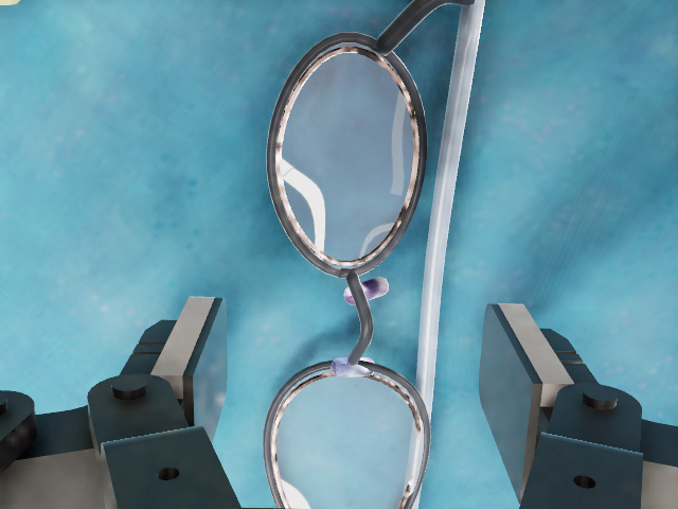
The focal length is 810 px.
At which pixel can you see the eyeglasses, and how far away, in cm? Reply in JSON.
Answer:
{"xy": [319, 444], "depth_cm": 17.9}

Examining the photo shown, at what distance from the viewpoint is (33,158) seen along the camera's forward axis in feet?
0.54

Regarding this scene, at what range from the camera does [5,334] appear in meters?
0.18

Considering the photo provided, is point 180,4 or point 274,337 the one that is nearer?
point 180,4

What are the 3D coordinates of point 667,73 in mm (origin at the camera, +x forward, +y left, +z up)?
(159, -65, 36)

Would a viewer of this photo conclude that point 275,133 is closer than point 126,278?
Yes

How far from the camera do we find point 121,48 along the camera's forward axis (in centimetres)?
15.6

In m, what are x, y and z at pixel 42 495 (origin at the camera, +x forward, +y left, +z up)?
(0.111, 0.041, -0.033)

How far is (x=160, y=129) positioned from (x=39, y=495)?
77mm

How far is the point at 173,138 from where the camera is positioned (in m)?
0.16

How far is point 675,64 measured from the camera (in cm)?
15.9

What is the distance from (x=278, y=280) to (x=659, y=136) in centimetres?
8.4

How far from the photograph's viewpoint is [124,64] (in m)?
0.16

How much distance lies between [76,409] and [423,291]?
76 millimetres

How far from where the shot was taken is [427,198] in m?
0.17

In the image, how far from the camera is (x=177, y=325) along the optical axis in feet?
0.47

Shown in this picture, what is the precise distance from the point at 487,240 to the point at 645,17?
0.05 m
